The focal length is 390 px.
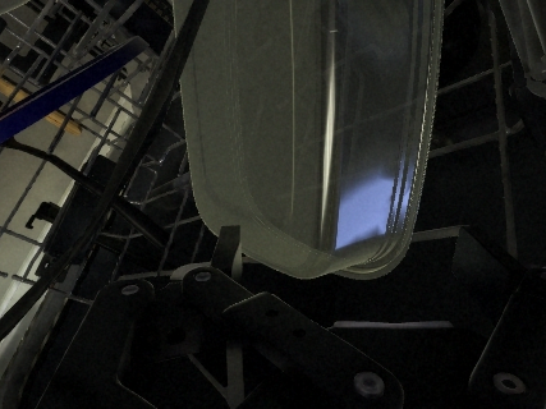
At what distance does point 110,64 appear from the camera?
0.231m

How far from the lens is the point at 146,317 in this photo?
0.338 ft

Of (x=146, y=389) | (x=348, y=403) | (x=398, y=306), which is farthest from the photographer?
(x=398, y=306)

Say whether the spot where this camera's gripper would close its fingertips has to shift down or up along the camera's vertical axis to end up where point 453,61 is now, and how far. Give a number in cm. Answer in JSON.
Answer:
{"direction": "up", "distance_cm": 27.1}

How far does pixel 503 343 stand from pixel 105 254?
0.548m

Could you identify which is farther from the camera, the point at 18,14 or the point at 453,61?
the point at 453,61

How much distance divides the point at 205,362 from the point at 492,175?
0.858 meters

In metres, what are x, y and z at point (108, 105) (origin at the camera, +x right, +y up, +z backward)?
(-0.285, 0.171, -0.694)

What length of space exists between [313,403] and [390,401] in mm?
15

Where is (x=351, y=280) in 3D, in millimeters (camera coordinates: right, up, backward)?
(185, -180, -923)

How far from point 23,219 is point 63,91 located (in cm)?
43.8

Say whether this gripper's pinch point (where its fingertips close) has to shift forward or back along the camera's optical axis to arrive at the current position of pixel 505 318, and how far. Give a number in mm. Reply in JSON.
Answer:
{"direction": "back", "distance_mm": 83}

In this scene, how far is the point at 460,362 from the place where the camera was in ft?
0.272

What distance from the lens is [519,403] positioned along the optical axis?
0.064 metres

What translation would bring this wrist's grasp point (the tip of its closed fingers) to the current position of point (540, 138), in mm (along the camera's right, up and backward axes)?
(69, 37, 28)

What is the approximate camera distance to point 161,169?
642 millimetres

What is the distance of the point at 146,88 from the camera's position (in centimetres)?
24.9

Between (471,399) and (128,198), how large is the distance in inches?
22.79

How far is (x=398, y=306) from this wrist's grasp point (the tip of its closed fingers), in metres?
0.706

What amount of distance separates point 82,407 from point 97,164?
1.572ft

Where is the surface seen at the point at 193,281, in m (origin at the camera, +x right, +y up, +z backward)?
(-0.022, -0.021, -0.108)

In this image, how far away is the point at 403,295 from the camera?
0.811m

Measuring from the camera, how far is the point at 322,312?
87.8 cm

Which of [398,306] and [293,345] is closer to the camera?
[293,345]

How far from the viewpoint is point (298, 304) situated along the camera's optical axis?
823mm

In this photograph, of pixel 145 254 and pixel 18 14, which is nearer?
pixel 145 254

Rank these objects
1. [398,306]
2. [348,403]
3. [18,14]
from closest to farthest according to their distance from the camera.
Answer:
1. [348,403]
2. [18,14]
3. [398,306]
